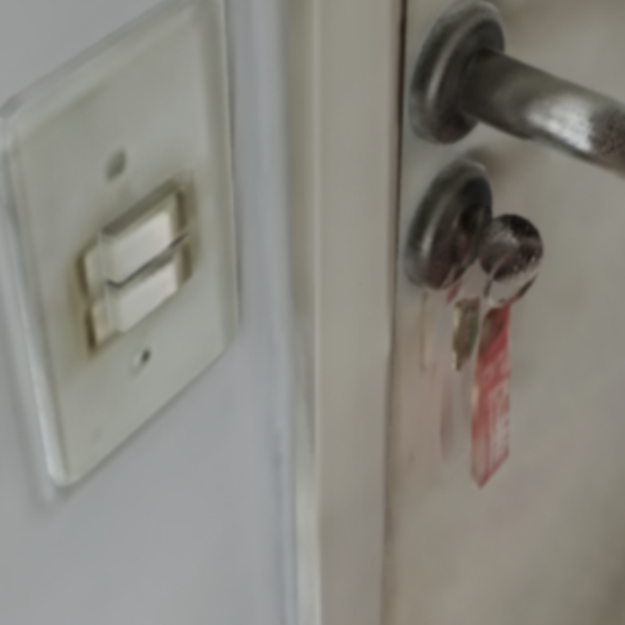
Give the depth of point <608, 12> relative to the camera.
62.5 centimetres.
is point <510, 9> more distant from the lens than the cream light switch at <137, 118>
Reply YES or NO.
YES.
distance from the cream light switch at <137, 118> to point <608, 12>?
31.2 centimetres.
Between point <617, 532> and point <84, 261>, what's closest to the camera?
Point <84, 261>.
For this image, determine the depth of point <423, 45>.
49.9 centimetres.
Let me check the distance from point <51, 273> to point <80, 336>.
2.5 centimetres.
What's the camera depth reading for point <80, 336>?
38.3 centimetres.
